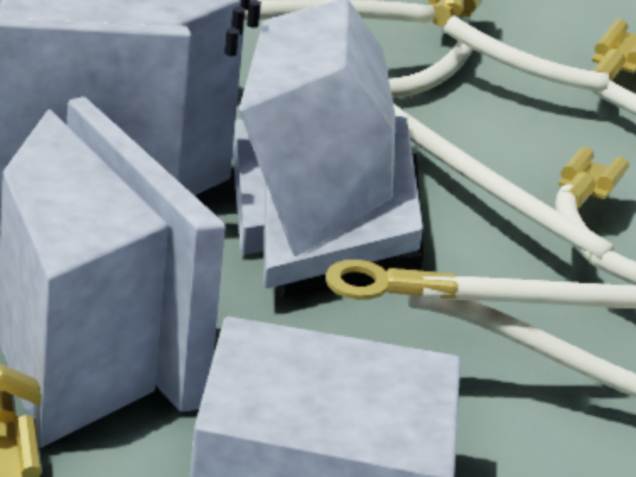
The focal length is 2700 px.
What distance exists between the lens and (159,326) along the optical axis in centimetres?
29.1

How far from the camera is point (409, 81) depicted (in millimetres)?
354

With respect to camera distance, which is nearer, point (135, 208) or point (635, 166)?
point (135, 208)

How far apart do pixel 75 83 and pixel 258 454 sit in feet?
0.201

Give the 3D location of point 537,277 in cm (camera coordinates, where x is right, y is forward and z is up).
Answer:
(2.6, 32.4, -0.5)

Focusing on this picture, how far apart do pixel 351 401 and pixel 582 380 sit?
4.2 centimetres

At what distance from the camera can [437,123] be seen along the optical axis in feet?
1.157

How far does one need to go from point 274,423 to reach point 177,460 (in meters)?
0.021

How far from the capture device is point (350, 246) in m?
0.313

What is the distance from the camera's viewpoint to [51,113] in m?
0.301

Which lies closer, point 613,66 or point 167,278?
point 167,278

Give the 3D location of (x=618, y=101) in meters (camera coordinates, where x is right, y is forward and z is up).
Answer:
(0.039, 0.353, 0.018)

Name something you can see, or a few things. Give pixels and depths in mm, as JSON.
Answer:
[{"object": "wire harness", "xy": [424, 290], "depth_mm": 292}]

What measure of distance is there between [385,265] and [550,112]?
5.1cm

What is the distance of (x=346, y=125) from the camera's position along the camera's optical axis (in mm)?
312

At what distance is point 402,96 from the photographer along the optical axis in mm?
358

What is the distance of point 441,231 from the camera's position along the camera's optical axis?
33.0cm
